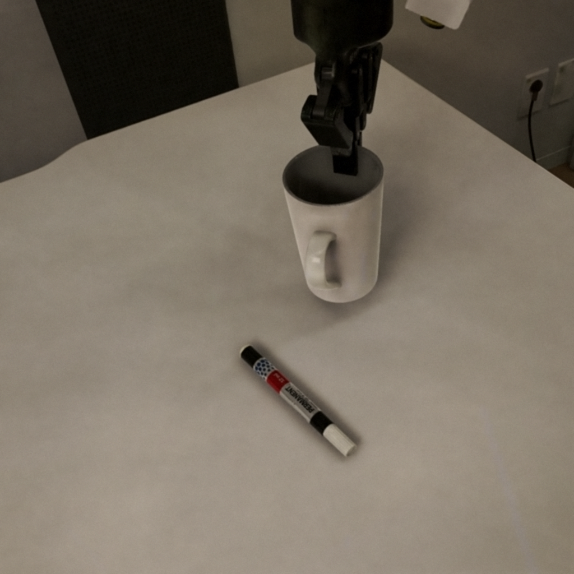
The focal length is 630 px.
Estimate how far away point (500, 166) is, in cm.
76.6
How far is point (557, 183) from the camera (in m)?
0.736
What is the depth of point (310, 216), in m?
0.508
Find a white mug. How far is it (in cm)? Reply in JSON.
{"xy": [335, 249], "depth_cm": 53.2}
